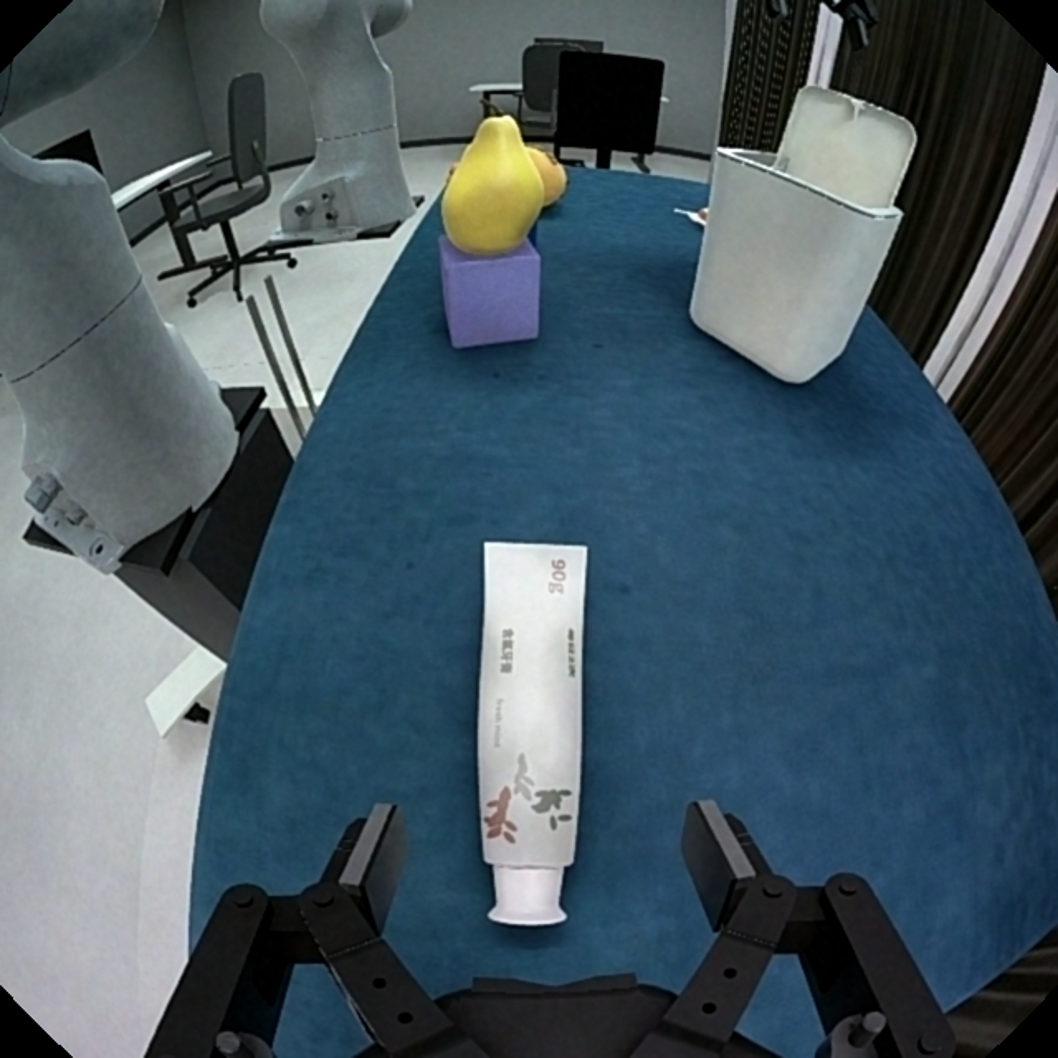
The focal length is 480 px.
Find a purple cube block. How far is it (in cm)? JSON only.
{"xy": [480, 283], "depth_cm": 32.1}
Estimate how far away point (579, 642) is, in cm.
21.9
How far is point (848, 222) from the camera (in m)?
0.225
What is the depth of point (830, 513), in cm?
27.7
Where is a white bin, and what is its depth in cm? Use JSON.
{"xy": [832, 228], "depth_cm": 23.6}
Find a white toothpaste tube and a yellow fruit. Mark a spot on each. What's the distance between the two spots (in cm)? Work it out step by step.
White toothpaste tube: at (514, 741), depth: about 17.9 cm
Yellow fruit: at (480, 187), depth: about 26.1 cm
Difference across the image: about 31.1 cm
Depth difference = 26.1 - 17.9 = 8.2 cm
Distance = sqrt(difference across the image^2 + depth difference^2) = sqrt(31.1^2 + 8.2^2) = 32.2 cm
